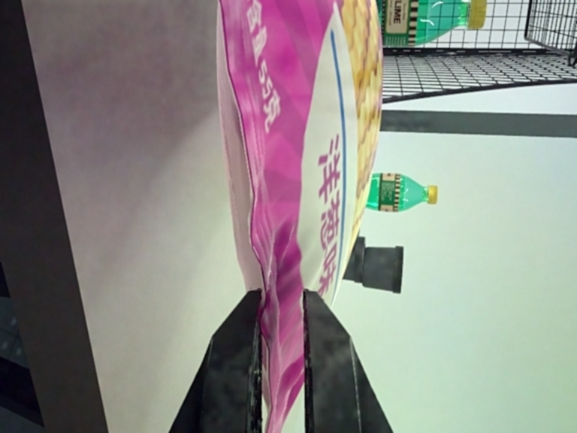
- distance from camera to the green soda bottle at (406, 195) (m)? Tell me briefly.
- From the lens, the green soda bottle at (406, 195) is about 0.814 metres away.
- Range to pixel (40, 407) (m)? Tell me briefly.
- Pixel (40, 407) appears at a camera distance of 0.182 metres.
- Depth check: is the black wire rack at (434, 51) in front of pixel (205, 226) from the camera's point of view? Return a boolean.
- false
- Which object has the greater depth, pixel (70, 39) or pixel (68, 373)? Tell me briefly.
- Of pixel (70, 39) and pixel (68, 373), the one farther from the camera is pixel (68, 373).
